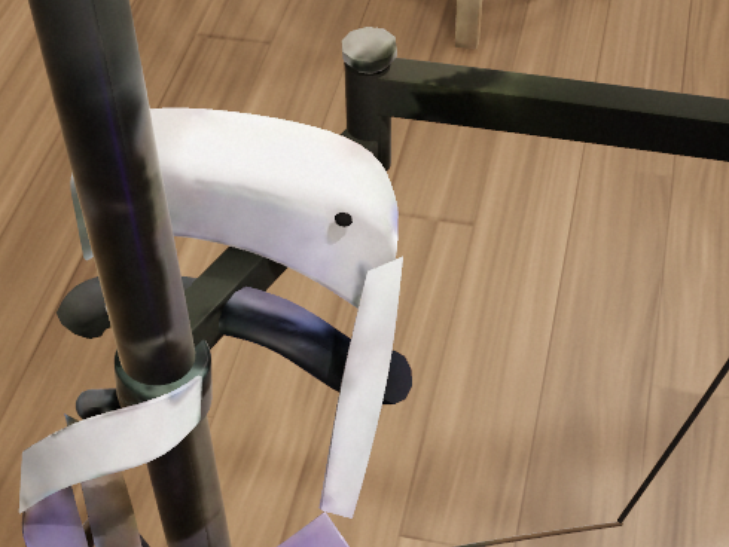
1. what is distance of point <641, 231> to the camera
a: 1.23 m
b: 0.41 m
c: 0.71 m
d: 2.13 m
d
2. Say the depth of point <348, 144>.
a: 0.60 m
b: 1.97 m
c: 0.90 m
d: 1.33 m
a
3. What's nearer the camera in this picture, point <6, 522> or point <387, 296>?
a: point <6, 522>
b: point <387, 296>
b
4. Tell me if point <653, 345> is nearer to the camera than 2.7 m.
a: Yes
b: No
a
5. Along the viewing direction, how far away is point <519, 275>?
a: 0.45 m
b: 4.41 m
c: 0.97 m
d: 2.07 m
d
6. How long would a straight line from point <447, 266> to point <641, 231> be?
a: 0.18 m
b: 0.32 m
b
